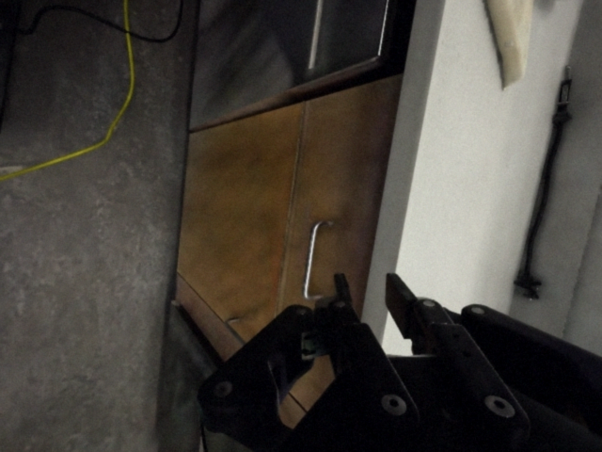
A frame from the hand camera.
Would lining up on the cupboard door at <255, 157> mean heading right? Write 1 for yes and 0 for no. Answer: 0
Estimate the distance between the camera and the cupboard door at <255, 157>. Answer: 51.6 centimeters
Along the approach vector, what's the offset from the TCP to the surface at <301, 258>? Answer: 22.3 centimeters
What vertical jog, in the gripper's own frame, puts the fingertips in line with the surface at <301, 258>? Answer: down by 6.1 centimeters
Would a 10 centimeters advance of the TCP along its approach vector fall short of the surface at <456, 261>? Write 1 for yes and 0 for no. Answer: 1
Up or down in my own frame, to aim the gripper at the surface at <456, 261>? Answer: down
